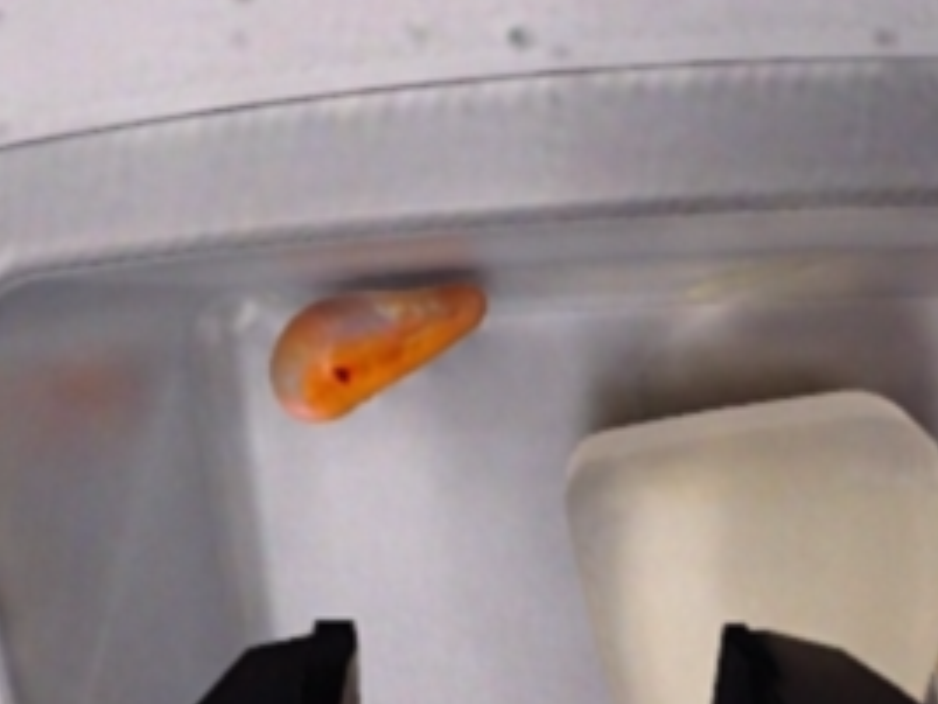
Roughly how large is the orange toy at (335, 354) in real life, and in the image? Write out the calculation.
Actual size: about 3.1 cm
Edge pixels: (275, 395), (438, 287)
Size in pixels = sqrt((438 - 275)^2 + (395 - 287)^2) = 196 px
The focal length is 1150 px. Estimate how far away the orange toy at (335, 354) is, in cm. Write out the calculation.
Distance = focal length * actual size / size in pixels = 1150 * 3.1 / 196 = 18.2 cm
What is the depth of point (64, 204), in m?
0.124
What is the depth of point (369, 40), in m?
0.116
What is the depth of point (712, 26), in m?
0.109
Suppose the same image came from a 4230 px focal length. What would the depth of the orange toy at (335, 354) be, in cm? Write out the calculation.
Distance = focal length * actual size / size in pixels = 4230 * 3.1 / 196 = 66.9 cm
